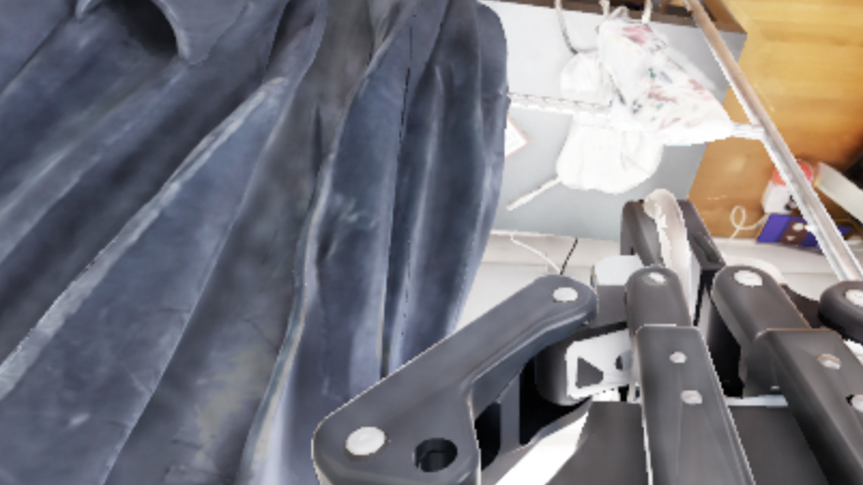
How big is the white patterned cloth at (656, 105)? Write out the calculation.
True span ~ 20.2 cm
Edge pixels: (599, 42), (691, 143)
Span in pixels = sqrt((691 - 599)**2 + (143 - 42)**2) = 137 px
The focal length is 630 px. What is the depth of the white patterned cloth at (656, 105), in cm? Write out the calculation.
Distance = focal length * true span / span in pixels = 630 * 20.2 / 137 = 92.9 cm
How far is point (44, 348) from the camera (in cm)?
37.5
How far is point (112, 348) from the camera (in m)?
0.402
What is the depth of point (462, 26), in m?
0.903
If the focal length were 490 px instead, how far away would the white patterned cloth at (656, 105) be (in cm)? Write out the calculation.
Distance = focal length * true span / span in pixels = 490 * 20.2 / 137 = 72.2 cm
